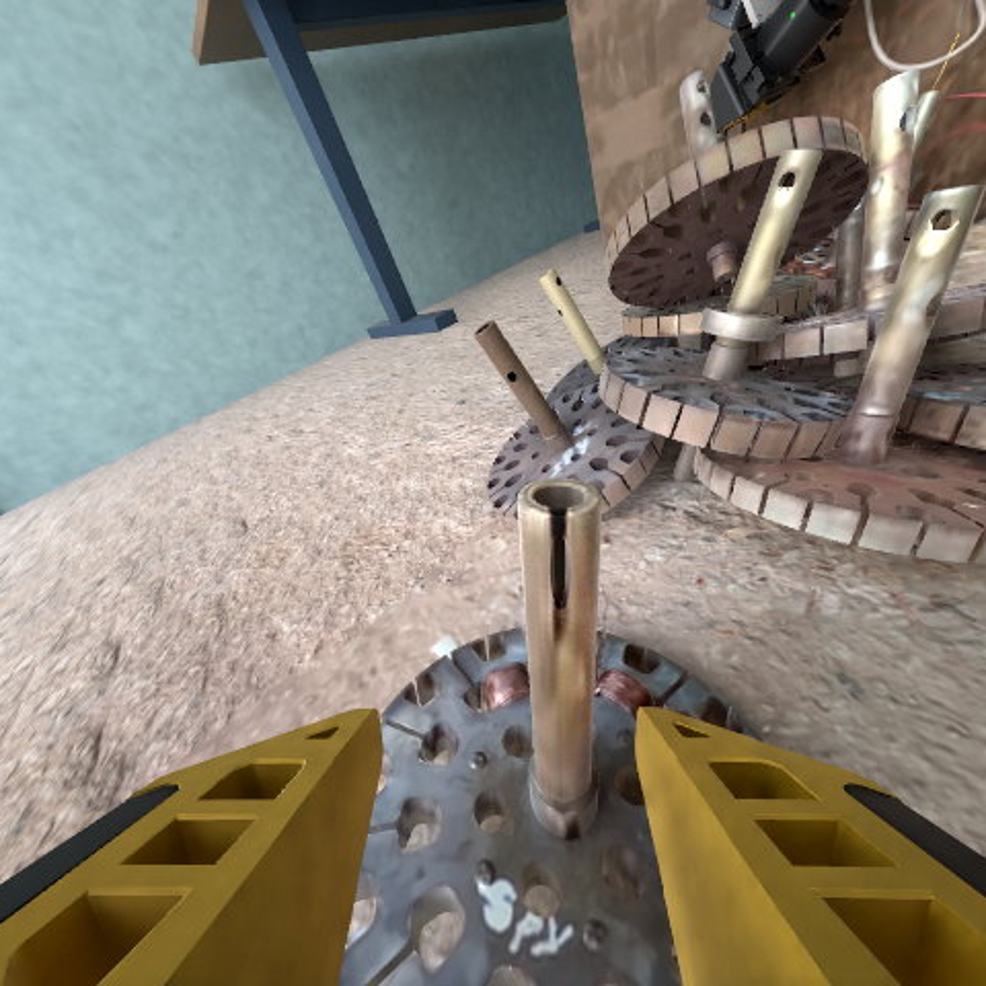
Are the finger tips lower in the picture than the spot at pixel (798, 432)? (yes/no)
Yes.

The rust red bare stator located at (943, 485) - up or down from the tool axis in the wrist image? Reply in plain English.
Move the hand up.

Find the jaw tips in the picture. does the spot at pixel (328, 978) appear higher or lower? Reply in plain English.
In the picture, the spot at pixel (328, 978) appears lower than the jaw tips.

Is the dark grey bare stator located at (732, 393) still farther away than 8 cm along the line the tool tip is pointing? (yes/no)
Yes.

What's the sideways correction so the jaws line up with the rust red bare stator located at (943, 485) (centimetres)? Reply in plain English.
17.2 cm to the right, more or less.

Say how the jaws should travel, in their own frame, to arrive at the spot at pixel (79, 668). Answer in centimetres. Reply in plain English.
The fingertips will meet the spot at pixel (79, 668) after a gripper-frame move of 35.5 cm to the left, 16.0 cm down and 19.7 cm forward.

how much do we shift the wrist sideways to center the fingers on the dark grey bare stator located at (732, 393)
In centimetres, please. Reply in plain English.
Maybe 11.5 cm to the right.

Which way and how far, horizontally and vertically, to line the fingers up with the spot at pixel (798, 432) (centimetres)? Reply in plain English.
It needs 13.1 cm to the right and 4.8 cm up.

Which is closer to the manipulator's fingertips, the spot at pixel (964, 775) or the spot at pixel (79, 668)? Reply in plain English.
The closer one is the spot at pixel (964, 775).

